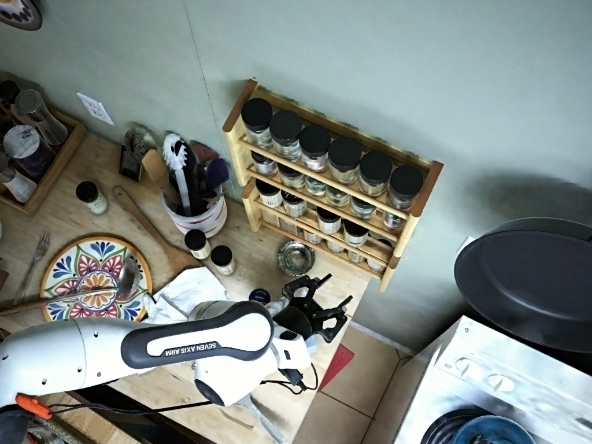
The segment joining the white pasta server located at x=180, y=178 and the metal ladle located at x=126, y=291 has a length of 0.33m.
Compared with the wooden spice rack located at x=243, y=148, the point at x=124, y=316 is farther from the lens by 0.52m.
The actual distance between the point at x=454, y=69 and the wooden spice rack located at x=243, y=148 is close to 0.46m.
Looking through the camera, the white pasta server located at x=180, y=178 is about 1.60m away.
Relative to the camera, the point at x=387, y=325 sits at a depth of 2.36m.
